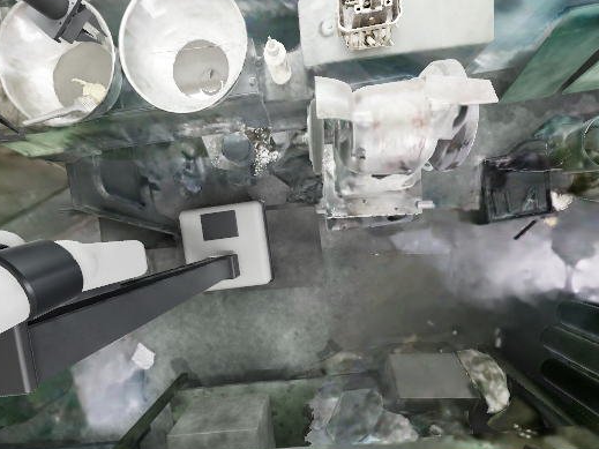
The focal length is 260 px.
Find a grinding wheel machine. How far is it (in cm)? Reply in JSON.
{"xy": [436, 131], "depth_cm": 38.4}
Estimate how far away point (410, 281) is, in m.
1.57
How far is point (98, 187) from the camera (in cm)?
105.9
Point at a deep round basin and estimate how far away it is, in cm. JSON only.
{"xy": [181, 80], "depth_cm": 68.8}
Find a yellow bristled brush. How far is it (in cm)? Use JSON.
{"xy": [82, 106], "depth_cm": 67.0}
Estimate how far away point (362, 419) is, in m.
1.15
